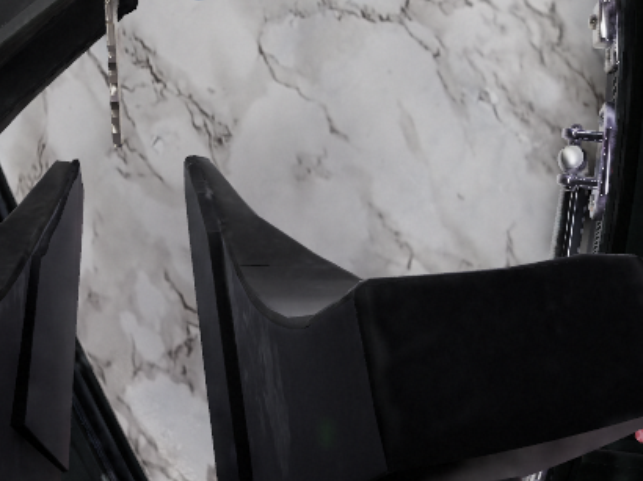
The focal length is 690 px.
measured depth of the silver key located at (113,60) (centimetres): 12.9
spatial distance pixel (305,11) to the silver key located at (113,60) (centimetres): 15.1
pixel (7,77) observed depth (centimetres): 14.5
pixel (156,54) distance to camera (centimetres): 28.5
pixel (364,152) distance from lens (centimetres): 26.6
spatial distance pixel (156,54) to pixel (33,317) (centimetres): 22.0
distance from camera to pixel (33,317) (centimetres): 8.7
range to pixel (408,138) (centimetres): 26.1
